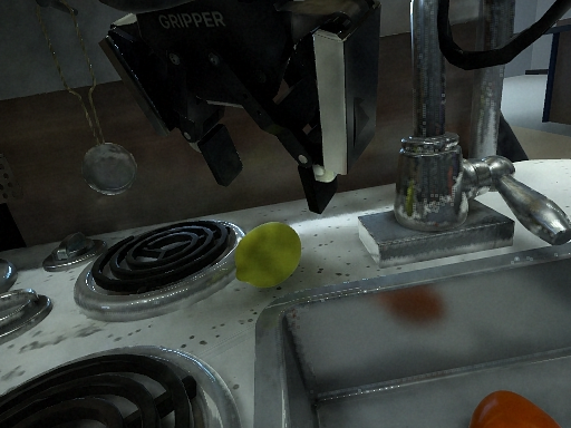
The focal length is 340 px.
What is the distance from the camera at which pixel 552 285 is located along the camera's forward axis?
0.681ft

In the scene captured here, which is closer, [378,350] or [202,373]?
[202,373]

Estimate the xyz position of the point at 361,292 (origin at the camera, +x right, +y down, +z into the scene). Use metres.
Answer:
(0.045, 0.046, 0.201)

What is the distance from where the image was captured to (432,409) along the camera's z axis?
20.1 cm

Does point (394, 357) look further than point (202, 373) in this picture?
Yes

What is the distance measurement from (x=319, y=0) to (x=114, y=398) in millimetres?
182

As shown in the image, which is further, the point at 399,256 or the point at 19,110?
the point at 19,110

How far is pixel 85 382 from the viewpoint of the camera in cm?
14.6

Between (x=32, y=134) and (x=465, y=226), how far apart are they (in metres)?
0.39

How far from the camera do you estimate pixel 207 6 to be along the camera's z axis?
5.01 inches

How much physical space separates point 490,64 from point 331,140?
0.06 meters

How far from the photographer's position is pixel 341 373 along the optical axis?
0.705 feet

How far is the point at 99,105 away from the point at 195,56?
22.6 centimetres

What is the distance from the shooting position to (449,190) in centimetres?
21.2

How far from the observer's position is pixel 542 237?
19.4 centimetres

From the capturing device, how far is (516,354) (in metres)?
0.22

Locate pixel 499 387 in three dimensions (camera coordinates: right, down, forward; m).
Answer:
(0.130, 0.105, 0.207)
